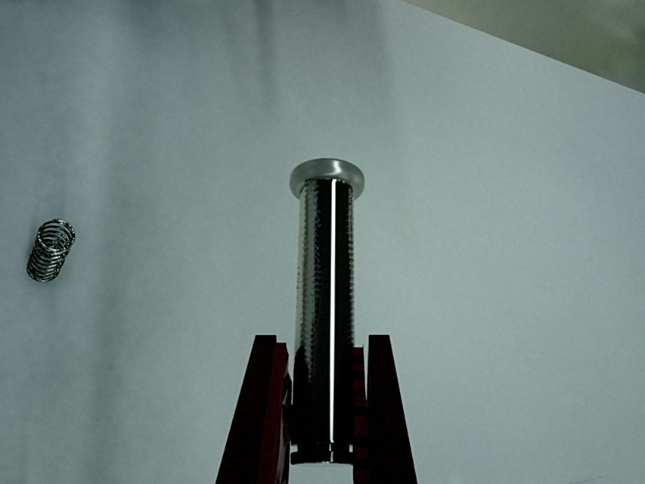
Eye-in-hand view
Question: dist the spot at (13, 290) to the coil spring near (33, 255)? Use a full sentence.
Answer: The Euclidean distance from the spot at (13, 290) to the coil spring near (33, 255) measures 2.9 centimetres.

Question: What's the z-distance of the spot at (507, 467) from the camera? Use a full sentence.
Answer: The z-distance from the camera to the spot at (507, 467) is 42.8 centimetres.

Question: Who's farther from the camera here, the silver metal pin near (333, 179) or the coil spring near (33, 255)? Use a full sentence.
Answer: Between the silver metal pin near (333, 179) and the coil spring near (33, 255), the object deeper in the scene is the coil spring.

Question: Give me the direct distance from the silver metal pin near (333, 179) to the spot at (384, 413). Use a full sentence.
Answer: The distance of the silver metal pin near (333, 179) from the spot at (384, 413) is about 5.0 centimetres.

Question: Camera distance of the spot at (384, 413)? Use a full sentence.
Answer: In this image, the depth of the spot at (384, 413) is roughly 9.2 centimetres.

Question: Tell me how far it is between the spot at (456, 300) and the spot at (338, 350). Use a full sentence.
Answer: Going straight from the spot at (456, 300) to the spot at (338, 350) covers 37.2 centimetres.

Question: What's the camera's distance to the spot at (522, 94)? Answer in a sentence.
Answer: The distance from the camera to the spot at (522, 94) comes out to 62.4 centimetres.

